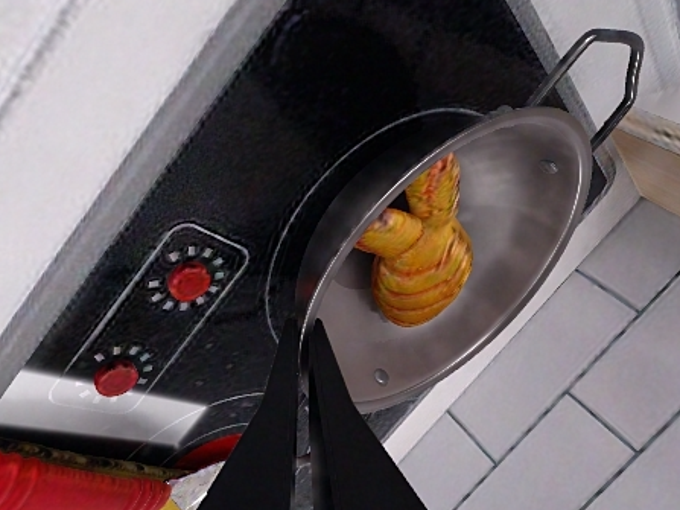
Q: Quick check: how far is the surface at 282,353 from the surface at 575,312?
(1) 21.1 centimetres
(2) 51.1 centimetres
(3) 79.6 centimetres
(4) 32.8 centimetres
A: (1) 21.1 centimetres
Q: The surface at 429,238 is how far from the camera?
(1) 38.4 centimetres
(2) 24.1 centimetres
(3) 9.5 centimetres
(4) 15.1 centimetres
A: (4) 15.1 centimetres
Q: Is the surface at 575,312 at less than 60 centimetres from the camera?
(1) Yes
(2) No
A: (1) Yes
